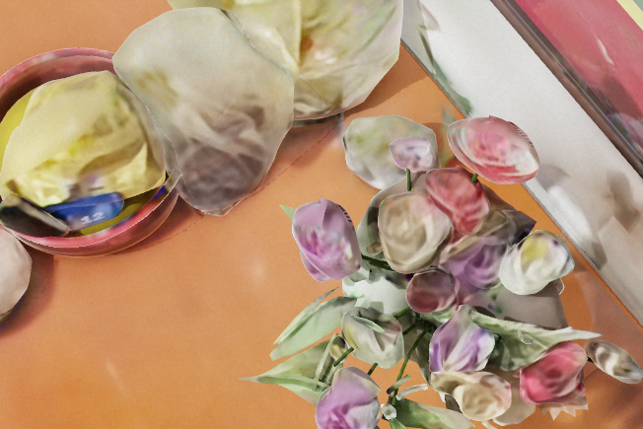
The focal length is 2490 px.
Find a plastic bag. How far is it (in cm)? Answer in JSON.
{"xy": [163, 58], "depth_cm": 209.0}
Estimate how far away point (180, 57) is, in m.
2.090
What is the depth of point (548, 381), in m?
1.872
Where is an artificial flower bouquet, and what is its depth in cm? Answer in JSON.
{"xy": [475, 253], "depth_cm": 184.6}
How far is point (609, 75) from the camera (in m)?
1.846
